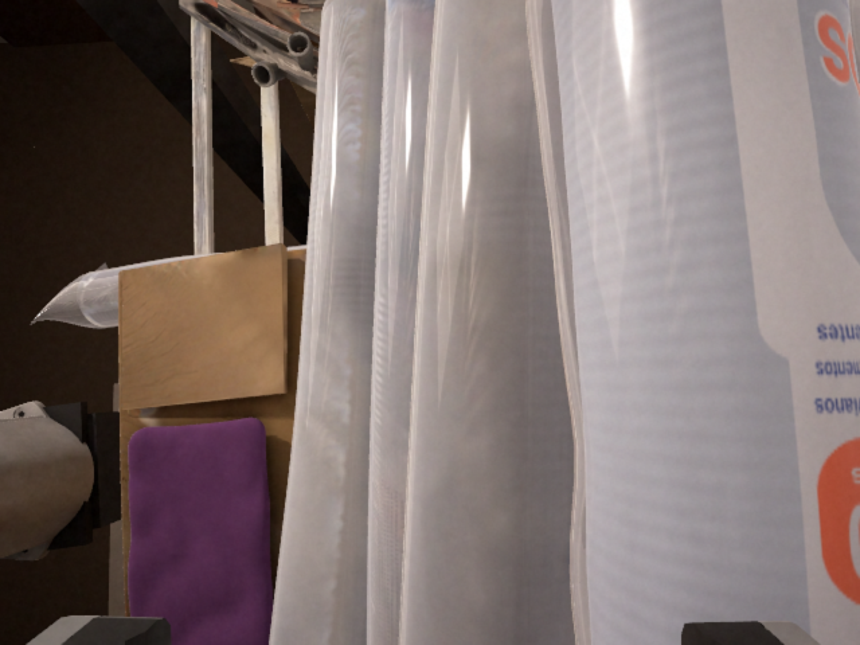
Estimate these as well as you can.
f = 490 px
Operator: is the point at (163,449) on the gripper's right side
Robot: Nope
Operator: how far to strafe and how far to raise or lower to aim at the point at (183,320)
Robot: 18.4 centimeters left and 5.4 centimeters up should do it.
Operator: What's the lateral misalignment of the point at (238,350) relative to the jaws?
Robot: 14.2 centimeters left to line up with the point at (238,350).
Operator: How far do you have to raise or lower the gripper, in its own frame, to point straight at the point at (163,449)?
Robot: The gripper's vertical error to the point at (163,449), expressed in its own frame, is 3.6 centimeters down.
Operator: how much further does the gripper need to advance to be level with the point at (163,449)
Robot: Looks like 26.4 centimeters.
